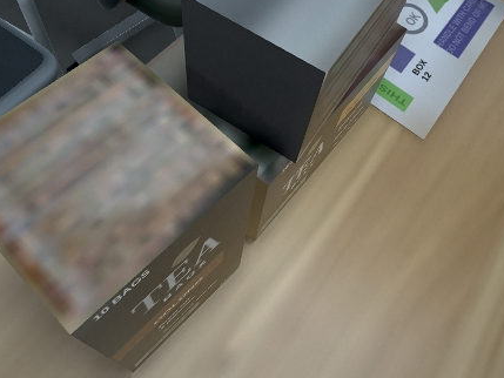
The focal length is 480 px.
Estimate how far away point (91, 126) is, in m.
0.197
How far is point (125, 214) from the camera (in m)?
0.181
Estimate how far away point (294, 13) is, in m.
0.207
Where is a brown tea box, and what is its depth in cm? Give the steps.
Pixel: (68, 210)
Edges: (20, 277), (206, 118)
Span in the image = √((206 − 20)² + (277 − 118)²) = 245 px
Physical span ≈ 9.1 cm
Distance from the camera = focal length × physical span / span in the image = 480 × 9.1 / 245 = 17.8 cm
